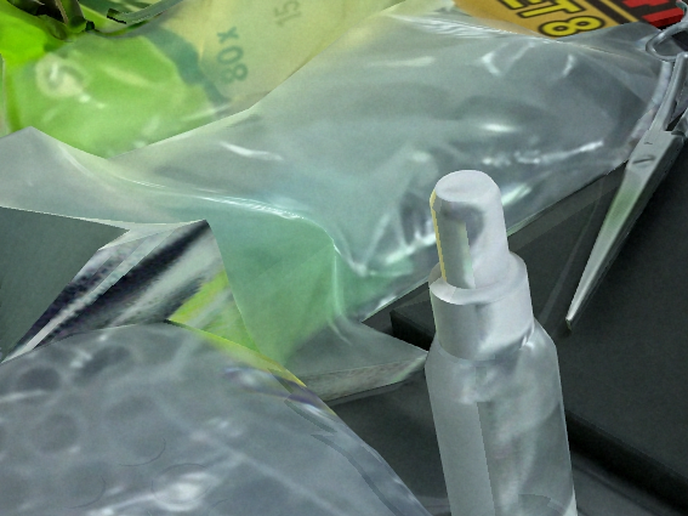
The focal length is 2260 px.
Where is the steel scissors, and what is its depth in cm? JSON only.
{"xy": [626, 211], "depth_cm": 63.9}
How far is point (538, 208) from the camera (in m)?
0.664
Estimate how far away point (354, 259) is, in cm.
65.0
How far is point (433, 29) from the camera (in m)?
0.720
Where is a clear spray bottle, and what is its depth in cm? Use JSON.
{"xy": [482, 408], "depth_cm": 51.9}
